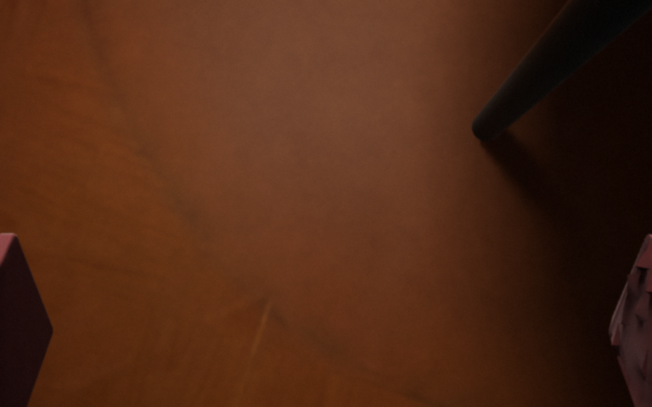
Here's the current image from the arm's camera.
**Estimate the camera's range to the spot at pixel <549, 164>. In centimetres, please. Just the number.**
109.5

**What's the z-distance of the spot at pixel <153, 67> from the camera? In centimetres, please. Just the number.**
111.7

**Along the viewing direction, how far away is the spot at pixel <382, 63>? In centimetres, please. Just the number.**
111.5

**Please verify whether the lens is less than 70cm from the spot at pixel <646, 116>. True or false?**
false

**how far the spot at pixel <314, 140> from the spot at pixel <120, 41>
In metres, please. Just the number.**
0.336

